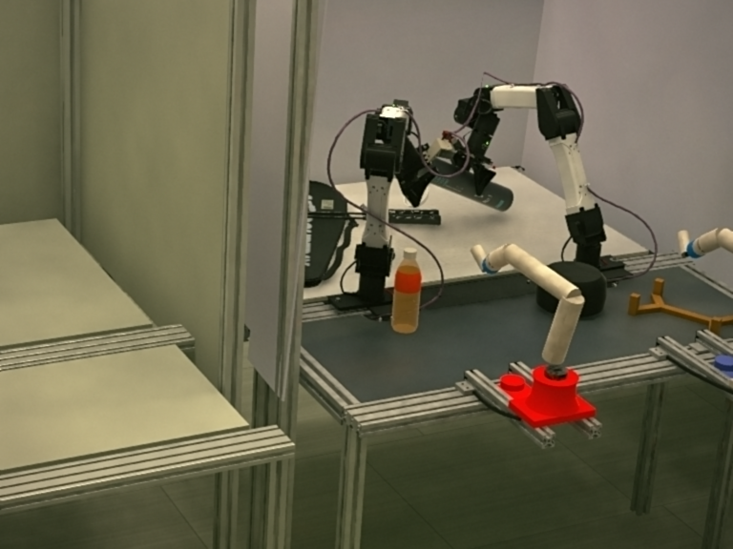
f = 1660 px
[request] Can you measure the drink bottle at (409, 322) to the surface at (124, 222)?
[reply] approx 0.76 m
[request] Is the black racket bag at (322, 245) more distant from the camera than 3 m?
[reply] Yes
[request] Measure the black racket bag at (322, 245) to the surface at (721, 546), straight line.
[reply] 1.34 m
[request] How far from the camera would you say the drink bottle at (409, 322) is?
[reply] Roughly 3.77 m.
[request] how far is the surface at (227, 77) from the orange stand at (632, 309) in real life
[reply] Somewhere around 1.25 m.
